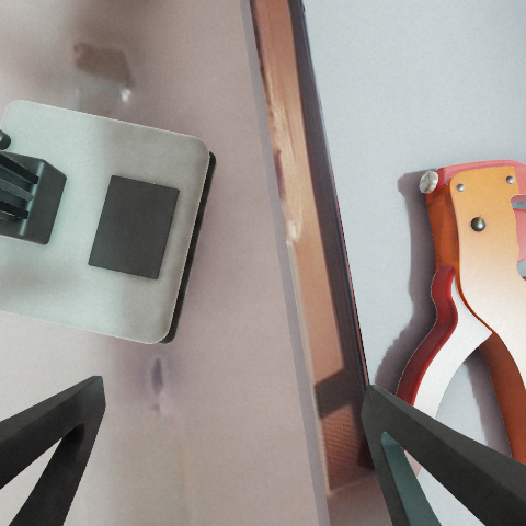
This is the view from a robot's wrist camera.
### Required end-effector translation to point [510, 439]? Give it in millimetres. Format: JSON Positive means right and up and forward.
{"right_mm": 143, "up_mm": -62, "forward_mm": 38}

### Can you confirm the jaws are lined up with point [435, 382] to within 50 mm? Format: JSON
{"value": false}

### Would a move to the left bring the gripper in line with point [459, 228]? Format: JSON
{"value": false}

